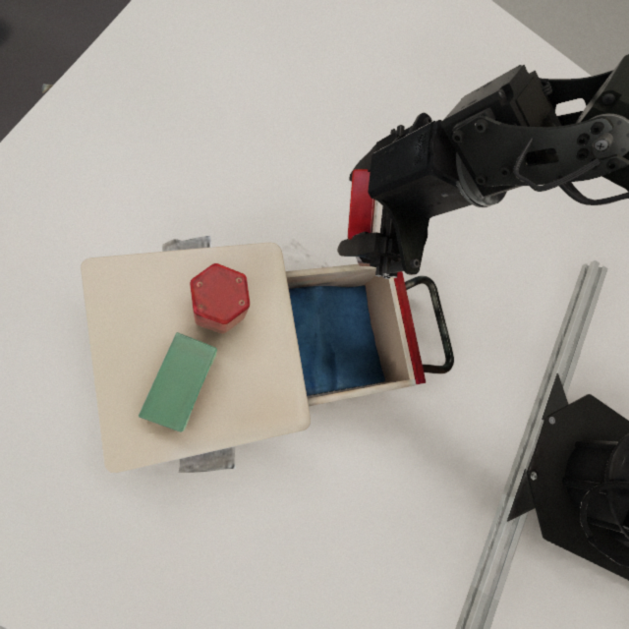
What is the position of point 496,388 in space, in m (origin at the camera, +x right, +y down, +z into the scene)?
(0.206, 0.084, 0.493)

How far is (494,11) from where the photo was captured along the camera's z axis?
24.12 inches

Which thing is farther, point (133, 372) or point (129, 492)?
point (129, 492)

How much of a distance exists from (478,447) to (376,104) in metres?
0.42

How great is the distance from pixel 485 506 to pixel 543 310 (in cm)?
24.0

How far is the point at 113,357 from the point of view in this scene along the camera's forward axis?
309 millimetres

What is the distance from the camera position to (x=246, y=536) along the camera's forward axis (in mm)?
401

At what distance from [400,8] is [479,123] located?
0.50 metres

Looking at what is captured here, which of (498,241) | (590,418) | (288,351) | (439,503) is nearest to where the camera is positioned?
(288,351)

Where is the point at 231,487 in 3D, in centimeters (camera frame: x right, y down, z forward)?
(-7.7, 16.2, 40.7)

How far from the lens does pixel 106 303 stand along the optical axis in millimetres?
315

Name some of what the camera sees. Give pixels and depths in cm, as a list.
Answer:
- red hexagonal block [218, 281]: 29.4 cm
- drawer [398, 327]: 38.3 cm
- green block [174, 393]: 28.5 cm

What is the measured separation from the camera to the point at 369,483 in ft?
1.44

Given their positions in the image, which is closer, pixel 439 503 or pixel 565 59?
pixel 439 503

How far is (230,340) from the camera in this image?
33.0cm

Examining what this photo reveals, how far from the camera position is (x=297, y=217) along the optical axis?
47.8 cm

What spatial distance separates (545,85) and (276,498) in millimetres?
380

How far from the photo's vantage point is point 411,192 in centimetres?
23.6
